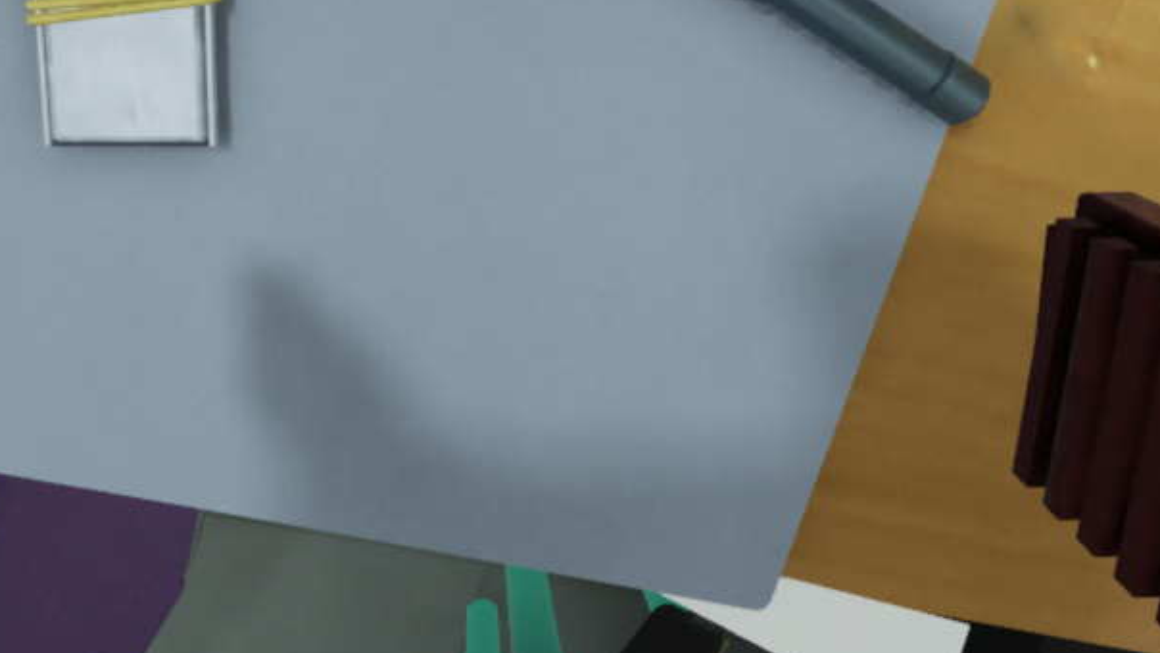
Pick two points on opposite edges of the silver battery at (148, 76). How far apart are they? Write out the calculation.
True span ~ 2.4 cm
Opposite edges: (40, 80), (216, 74)
Apparent span = sqrt((216 - 40)**2 + (80 - 74)**2) = 176 px
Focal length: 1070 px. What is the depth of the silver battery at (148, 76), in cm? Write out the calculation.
Depth = focal length * true span / apparent span = 1070 * 2.4 / 176 = 14.6 cm
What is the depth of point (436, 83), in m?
0.16
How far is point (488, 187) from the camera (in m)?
0.16
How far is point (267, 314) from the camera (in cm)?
16.1
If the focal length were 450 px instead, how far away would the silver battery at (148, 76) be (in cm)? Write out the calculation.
Depth = focal length * true span / apparent span = 450 * 2.4 / 176 = 6.1 cm
